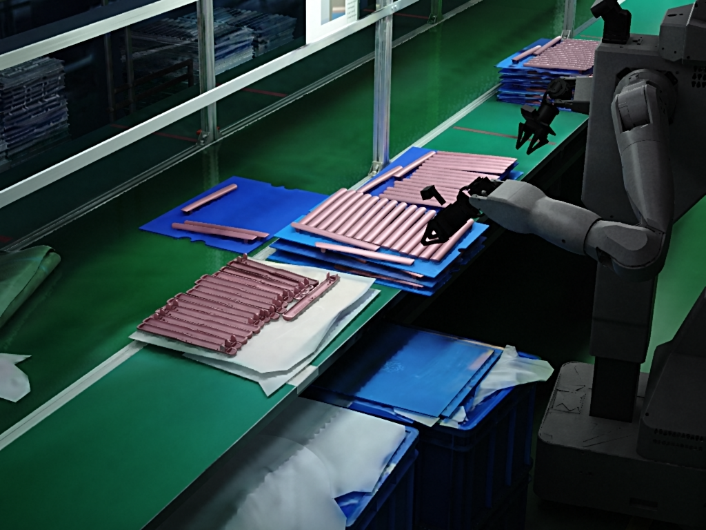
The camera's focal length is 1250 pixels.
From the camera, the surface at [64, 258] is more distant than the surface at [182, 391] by 0.65m.
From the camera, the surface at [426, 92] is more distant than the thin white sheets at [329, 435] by 2.01m.
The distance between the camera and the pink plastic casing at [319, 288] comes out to 3.18m.
